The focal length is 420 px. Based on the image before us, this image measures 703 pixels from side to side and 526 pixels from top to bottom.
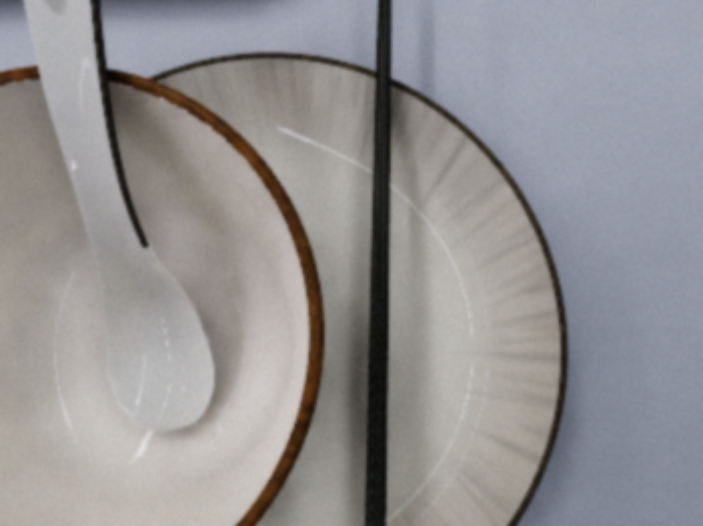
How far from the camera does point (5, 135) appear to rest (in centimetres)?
10.9

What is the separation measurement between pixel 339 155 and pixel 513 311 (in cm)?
8.2

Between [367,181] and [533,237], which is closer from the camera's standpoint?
[533,237]

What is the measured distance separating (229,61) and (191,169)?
0.05 metres

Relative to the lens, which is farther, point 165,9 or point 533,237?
point 165,9

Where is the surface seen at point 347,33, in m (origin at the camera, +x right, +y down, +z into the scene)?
(-0.001, -0.085, 0.182)

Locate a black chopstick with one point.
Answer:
[379,361]

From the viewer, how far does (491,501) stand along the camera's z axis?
0.372ft

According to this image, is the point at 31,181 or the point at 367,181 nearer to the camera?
the point at 31,181

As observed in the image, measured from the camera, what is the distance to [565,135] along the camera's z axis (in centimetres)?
16.5

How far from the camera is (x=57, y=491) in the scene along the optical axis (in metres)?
0.11

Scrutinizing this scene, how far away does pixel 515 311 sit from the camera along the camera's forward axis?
0.13 metres

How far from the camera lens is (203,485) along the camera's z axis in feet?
0.36

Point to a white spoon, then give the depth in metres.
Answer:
[69, 47], 0.093 metres

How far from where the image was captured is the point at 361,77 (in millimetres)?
144

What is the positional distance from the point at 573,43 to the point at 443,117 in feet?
0.25

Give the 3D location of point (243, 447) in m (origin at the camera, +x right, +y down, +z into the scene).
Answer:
(-0.032, 0.057, 0.117)

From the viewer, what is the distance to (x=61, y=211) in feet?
0.42

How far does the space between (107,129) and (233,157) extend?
0.087 ft
